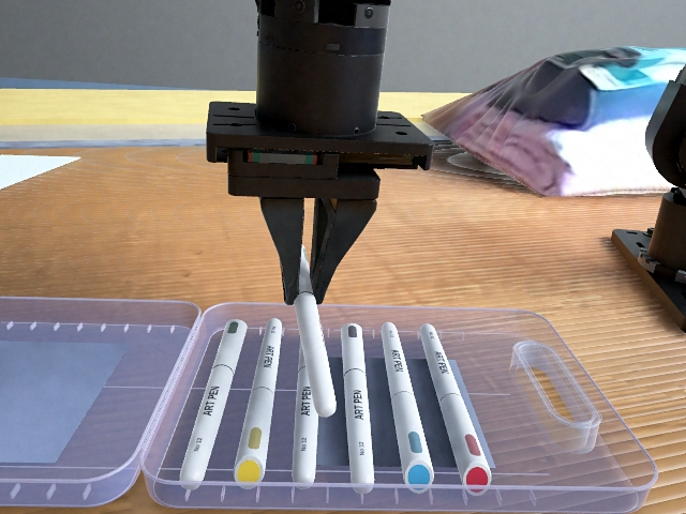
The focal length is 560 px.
spatial distance the marker located at (314, 369) to the surface at (363, 187): 3.4 inches
the marker located at (314, 369) distance to camera: 10.1 inches
depth of the surface at (363, 187): 10.0 inches
est. distance the surface at (127, 206) to the surface at (337, 450): 16.9 inches
the surface at (255, 178) ↔ the surface at (452, 444) distance: 5.8 inches
shallower of the surface at (452, 444) and the surface at (432, 266): the surface at (452, 444)
